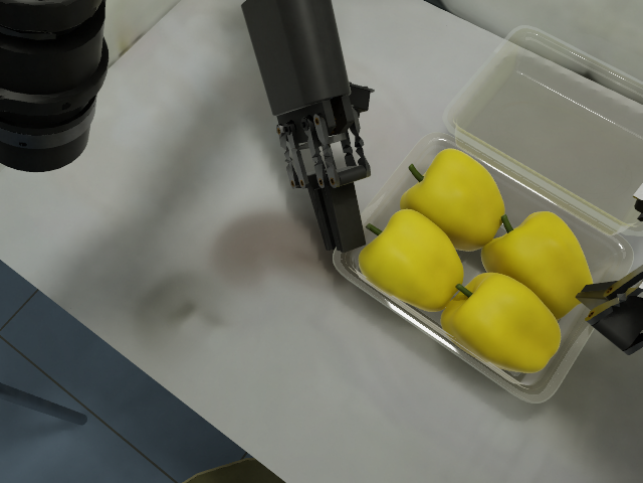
<question>Which of the two, point <85, 393> or the yellow pepper at <496, 318>, is further from the camera?</question>
<answer>point <85, 393></answer>
<question>Which of the two, point <28, 8> or point <526, 278>, is further from the camera?</question>
<answer>point <526, 278></answer>
<question>Which of the two, point <294, 148> or point <176, 433>, is further from the camera?</question>
<answer>point <176, 433></answer>
